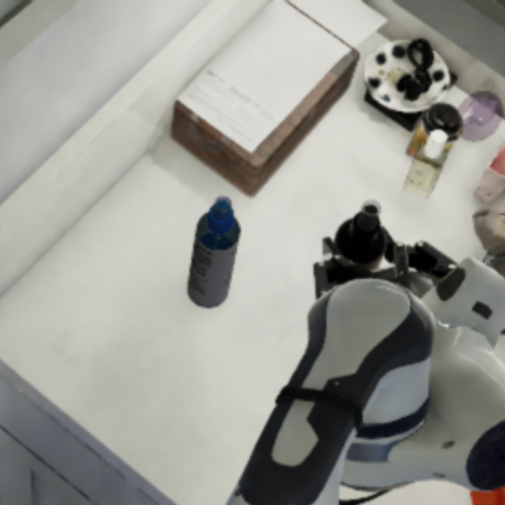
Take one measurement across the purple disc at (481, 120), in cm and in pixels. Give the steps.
Actual size ~ 6.6 cm
Edge pixels: (477, 87), (484, 140)
Size in the image = sqrt((484 - 477)**2 + (140 - 87)**2) = 53 px
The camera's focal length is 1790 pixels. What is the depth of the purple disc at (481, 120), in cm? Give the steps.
Distance = focal length * actual size / size in the image = 1790 * 6.6 / 53 = 222.9 cm
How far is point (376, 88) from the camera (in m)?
2.107
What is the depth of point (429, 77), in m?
2.091
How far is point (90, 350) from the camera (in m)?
1.990
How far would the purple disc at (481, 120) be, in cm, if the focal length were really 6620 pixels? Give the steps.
Distance = focal length * actual size / size in the image = 6620 * 6.6 / 53 = 824.4 cm
